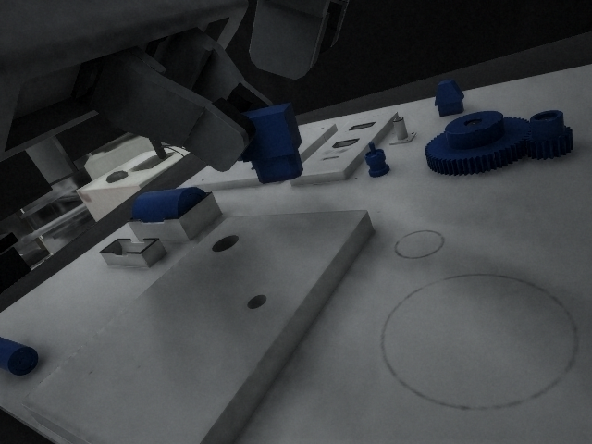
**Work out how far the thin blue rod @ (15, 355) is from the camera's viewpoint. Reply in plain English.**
The depth of the thin blue rod @ (15, 355) is 22.2 centimetres.

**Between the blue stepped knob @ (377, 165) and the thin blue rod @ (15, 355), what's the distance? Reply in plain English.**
The straight-line distance between the blue stepped knob @ (377, 165) and the thin blue rod @ (15, 355) is 23.9 centimetres.

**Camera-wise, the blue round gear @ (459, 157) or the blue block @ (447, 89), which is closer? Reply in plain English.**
Between the blue round gear @ (459, 157) and the blue block @ (447, 89), the one more in the foreground is the blue round gear.

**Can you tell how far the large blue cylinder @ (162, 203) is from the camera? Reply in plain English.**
The photo places the large blue cylinder @ (162, 203) at a depth of 31.2 centimetres.

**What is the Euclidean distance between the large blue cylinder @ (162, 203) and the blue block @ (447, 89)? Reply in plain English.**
Straight-line distance, the large blue cylinder @ (162, 203) to the blue block @ (447, 89): 23.7 centimetres.

